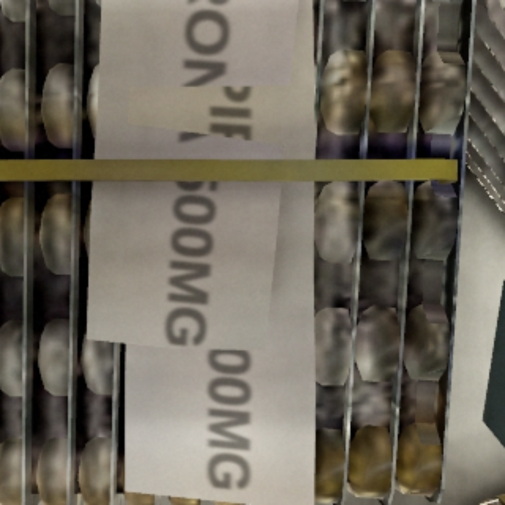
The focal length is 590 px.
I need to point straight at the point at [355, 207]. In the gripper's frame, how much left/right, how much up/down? Right by 2.2 cm and up by 1.8 cm.
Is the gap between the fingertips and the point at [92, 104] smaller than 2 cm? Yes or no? No.
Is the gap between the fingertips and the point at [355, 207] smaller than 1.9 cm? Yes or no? No.
